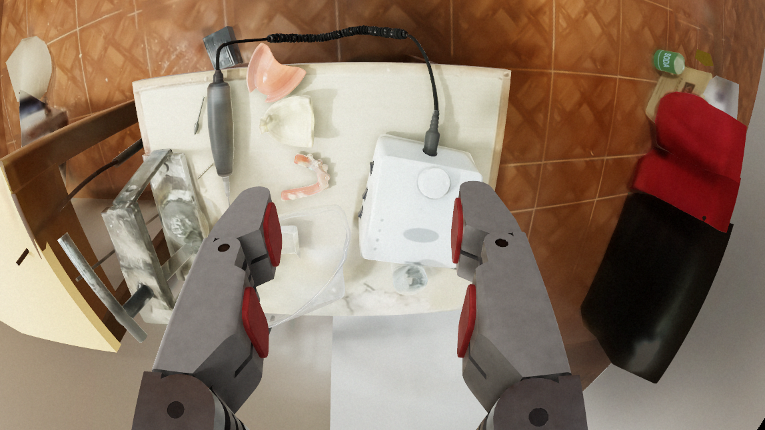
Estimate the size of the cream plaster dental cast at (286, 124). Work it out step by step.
Physical size ≈ 4.9 cm
Edges: (286, 98), (286, 144)
Apparent size = 144 - 98 = 46 px
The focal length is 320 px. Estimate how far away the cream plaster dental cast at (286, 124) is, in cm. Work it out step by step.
Depth = focal length · physical size / apparent size = 320 · 4.9 / 46 = 34.1 cm
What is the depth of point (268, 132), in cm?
32.6
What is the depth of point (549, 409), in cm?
6.0
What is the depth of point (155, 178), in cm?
35.3
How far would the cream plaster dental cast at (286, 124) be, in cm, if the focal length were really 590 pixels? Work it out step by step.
Depth = focal length · physical size / apparent size = 590 · 4.9 / 46 = 62.8 cm
